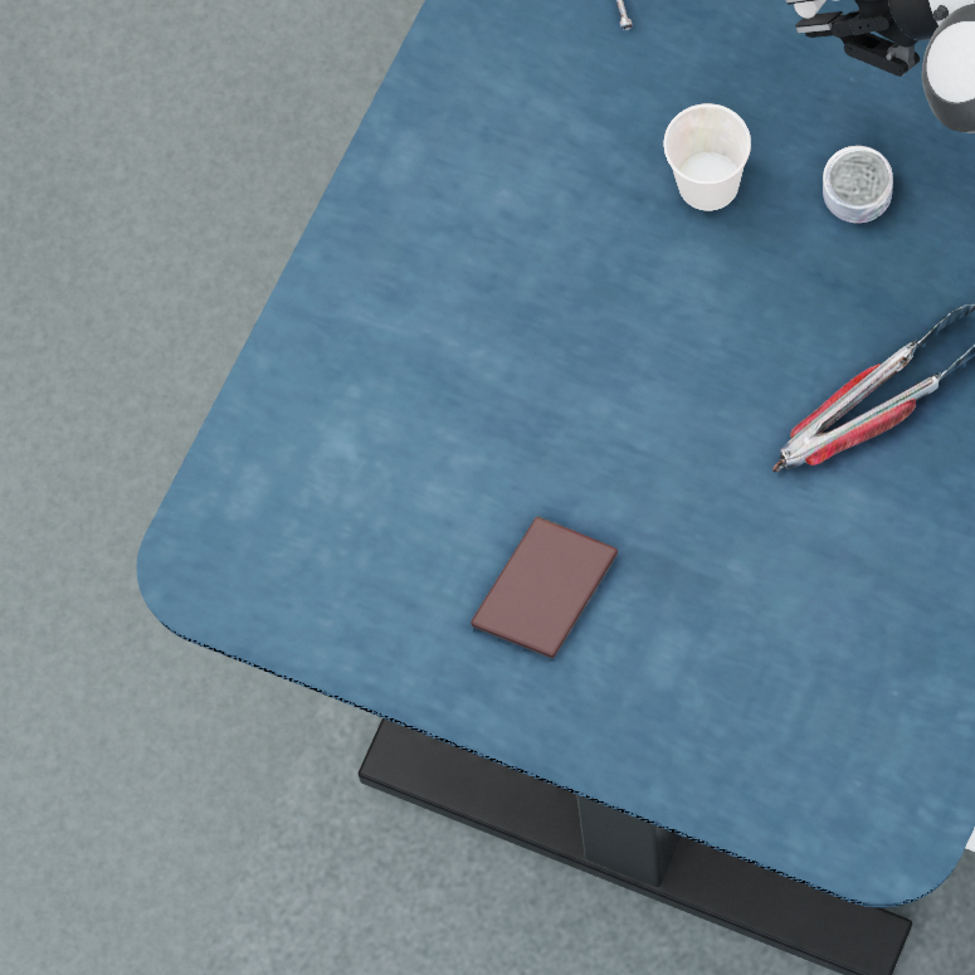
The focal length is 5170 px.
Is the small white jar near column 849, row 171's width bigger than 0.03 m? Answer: yes
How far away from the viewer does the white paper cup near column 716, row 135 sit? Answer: 4.5 m
